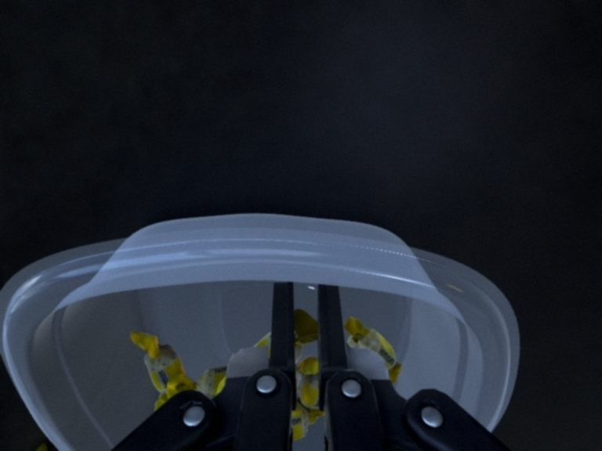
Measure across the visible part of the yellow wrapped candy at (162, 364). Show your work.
Real span ~ 1.6 cm
Edges: (148, 369), (180, 359)
Span in the image = sqrt((180 - 148)**2 + (369 - 359)**2) = 34 px
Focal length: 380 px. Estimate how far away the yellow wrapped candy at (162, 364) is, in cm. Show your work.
Distance from the camera = focal length * real span / span in the image = 380 * 1.6 / 34 = 17.9 cm
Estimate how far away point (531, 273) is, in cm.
17.4
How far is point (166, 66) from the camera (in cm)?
12.4
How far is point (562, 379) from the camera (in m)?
0.22
